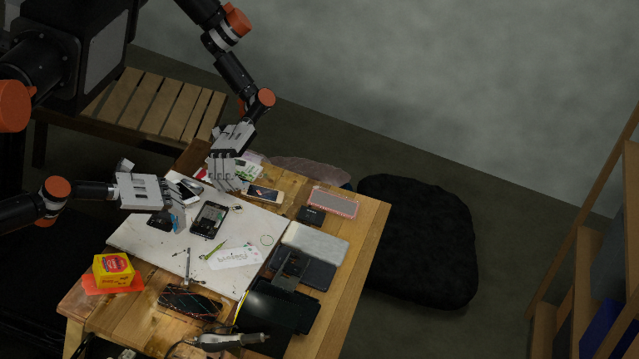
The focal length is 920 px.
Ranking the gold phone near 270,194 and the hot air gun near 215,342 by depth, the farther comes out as the gold phone.
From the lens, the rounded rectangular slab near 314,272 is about 2.65m away.
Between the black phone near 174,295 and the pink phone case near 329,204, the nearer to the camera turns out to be the black phone.
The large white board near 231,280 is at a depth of 2.54m.
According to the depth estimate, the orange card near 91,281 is 2.43m from the camera.
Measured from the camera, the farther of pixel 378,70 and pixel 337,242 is pixel 378,70.
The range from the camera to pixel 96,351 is 3.21m.
